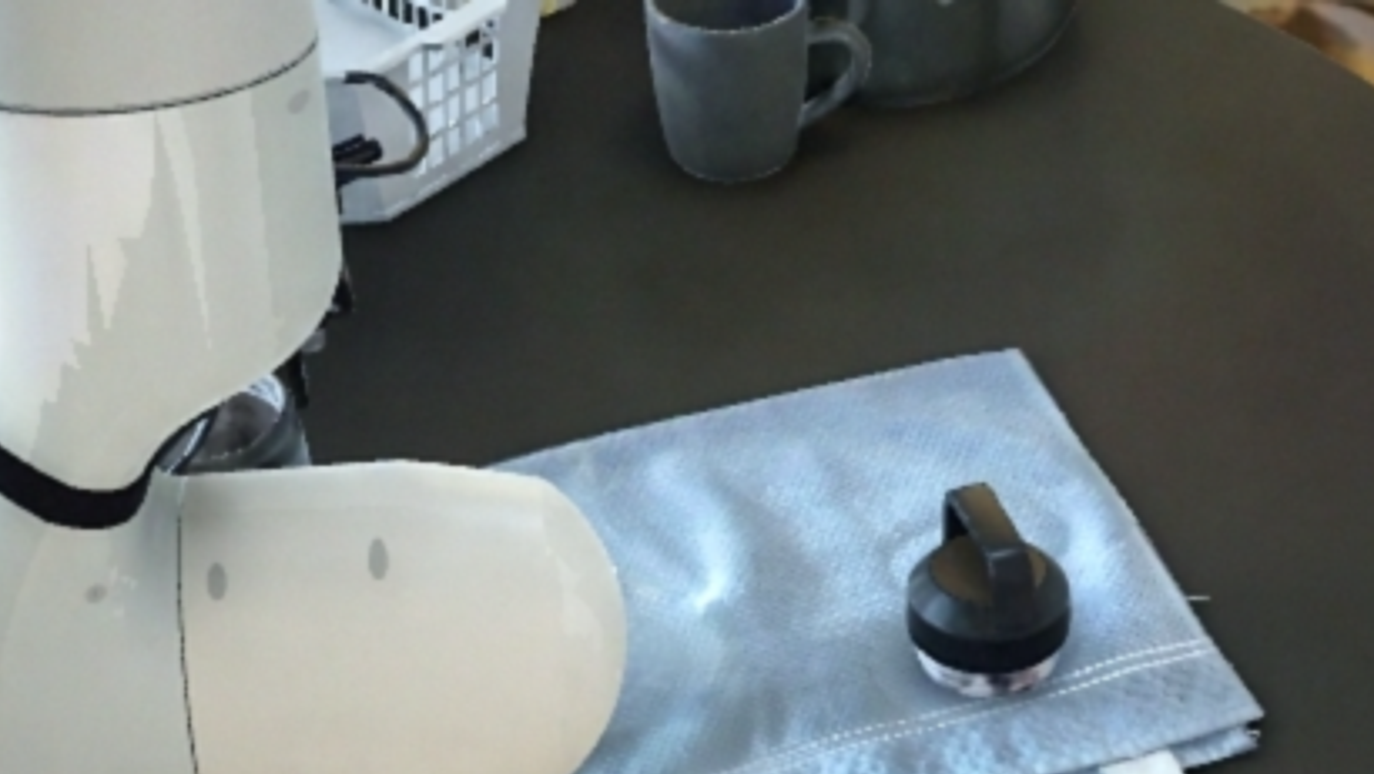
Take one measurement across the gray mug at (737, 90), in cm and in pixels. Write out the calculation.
Physical size ≈ 11.1 cm
Edge pixels: (654, 90), (857, 90)
Apparent size = 857 - 654 = 203 px
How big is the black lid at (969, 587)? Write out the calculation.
Physical size ≈ 7.9 cm
Edge pixels: (916, 563), (1068, 632)
Apparent size = √((1068 - 916)² + (632 - 563)²) = 167 px
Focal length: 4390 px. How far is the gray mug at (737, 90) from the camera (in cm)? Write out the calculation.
Depth = focal length · physical size / apparent size = 4390 · 11.1 / 203 = 240.0 cm
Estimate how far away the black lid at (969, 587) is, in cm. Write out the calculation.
Depth = focal length · physical size / apparent size = 4390 · 7.9 / 167 = 207.7 cm
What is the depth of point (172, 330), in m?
1.233
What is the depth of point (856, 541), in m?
2.158
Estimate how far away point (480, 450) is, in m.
2.224
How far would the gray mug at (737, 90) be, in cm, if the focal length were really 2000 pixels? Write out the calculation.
Depth = focal length · physical size / apparent size = 2000 · 11.1 / 203 = 109.4 cm
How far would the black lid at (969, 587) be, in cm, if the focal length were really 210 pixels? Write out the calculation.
Depth = focal length · physical size / apparent size = 210 · 7.9 / 167 = 9.9 cm
